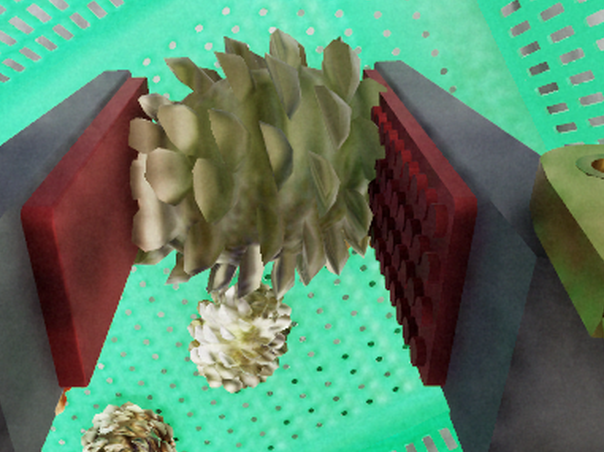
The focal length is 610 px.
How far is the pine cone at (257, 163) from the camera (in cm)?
8.9
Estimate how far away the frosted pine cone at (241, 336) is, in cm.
23.4
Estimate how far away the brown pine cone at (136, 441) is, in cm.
26.0
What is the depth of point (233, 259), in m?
0.09
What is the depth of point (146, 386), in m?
0.26
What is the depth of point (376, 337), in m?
0.25
